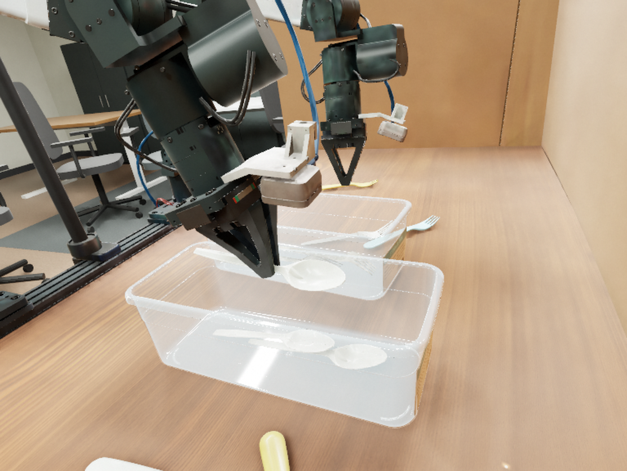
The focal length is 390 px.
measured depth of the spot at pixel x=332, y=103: 59.4 centimeters
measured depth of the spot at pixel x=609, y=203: 48.9 centimeters
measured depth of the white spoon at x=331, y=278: 37.0 centimeters
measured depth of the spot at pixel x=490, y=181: 85.6 centimeters
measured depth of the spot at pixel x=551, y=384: 36.0 centimeters
